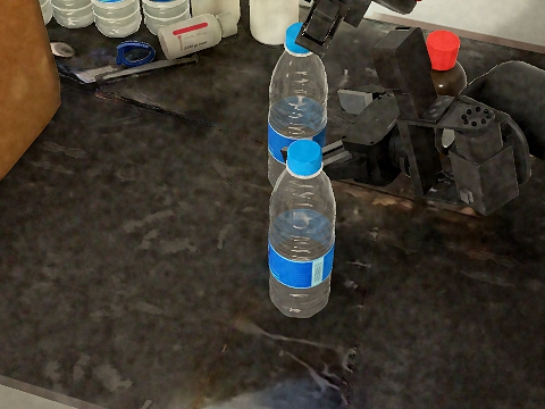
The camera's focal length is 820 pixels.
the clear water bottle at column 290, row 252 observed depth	75.4 cm
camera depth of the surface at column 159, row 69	108.3 cm
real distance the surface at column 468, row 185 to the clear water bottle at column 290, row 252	17.9 cm
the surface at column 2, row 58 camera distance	89.6 cm
